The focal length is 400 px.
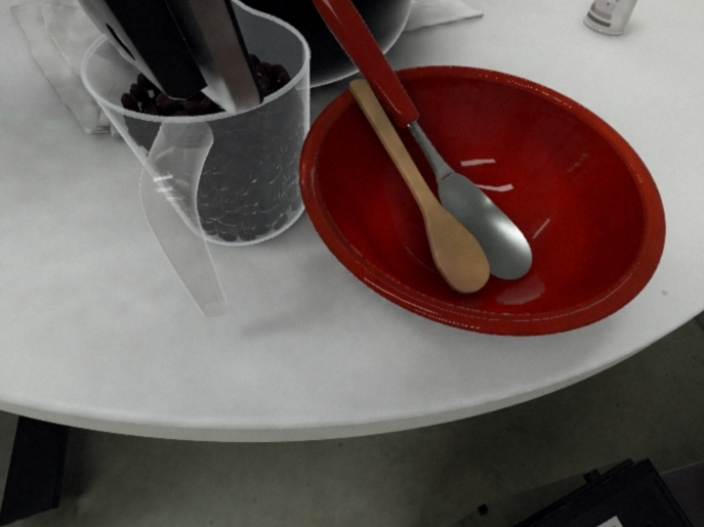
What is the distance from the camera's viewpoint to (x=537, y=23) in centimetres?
35.3

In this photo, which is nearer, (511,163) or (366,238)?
(366,238)

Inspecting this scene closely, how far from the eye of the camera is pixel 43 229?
227 mm

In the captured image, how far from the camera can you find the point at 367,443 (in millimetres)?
822

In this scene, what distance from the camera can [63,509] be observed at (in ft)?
2.647

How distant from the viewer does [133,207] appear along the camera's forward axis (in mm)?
233

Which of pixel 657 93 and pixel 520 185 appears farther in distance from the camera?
pixel 657 93

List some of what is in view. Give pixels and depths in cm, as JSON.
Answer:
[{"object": "wooden utensil", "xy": [450, 256], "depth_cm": 18.4}]

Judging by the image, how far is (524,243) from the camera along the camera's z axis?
0.635ft

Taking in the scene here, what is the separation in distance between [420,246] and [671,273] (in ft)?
0.466

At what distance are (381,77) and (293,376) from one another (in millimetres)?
146

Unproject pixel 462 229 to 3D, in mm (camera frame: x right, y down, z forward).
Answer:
(57, -18, 189)

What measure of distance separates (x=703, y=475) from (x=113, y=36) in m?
0.716

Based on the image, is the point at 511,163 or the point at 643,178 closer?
the point at 643,178

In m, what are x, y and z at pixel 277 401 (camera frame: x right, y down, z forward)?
(-0.025, 0.053, 0.177)

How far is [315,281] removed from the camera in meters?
0.205

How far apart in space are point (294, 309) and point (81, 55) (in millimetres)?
256

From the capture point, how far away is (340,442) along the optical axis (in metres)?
0.826
